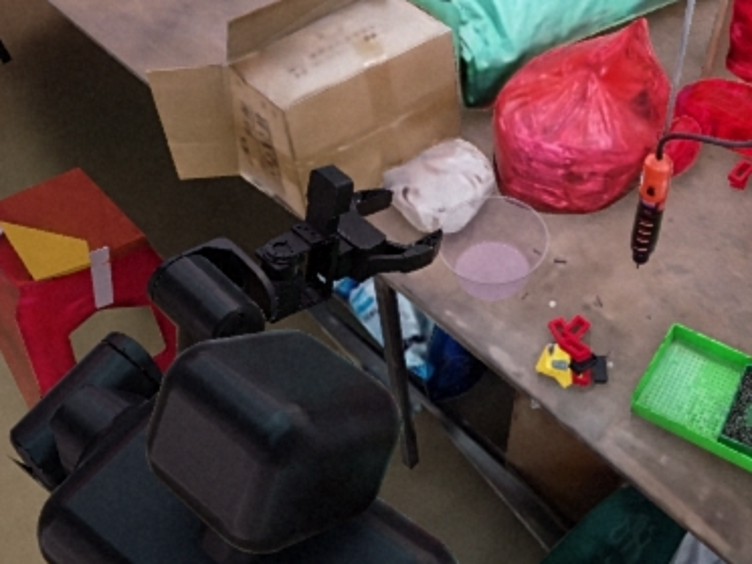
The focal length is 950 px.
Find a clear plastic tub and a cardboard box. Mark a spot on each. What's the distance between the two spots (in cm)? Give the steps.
Clear plastic tub: at (488, 255), depth ≈ 147.9 cm
Cardboard box: at (263, 110), depth ≈ 142.9 cm
Offset across the image ≈ 40.3 cm
Depth offset = 147.9 - 142.9 = 5.0 cm
Straight-line distance = sqrt(offset across the image^2 + depth offset^2) = sqrt(40.3^2 + 5.0^2) = 40.6 cm
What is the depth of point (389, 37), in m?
1.477
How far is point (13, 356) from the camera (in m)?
2.003
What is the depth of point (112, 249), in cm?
178.8
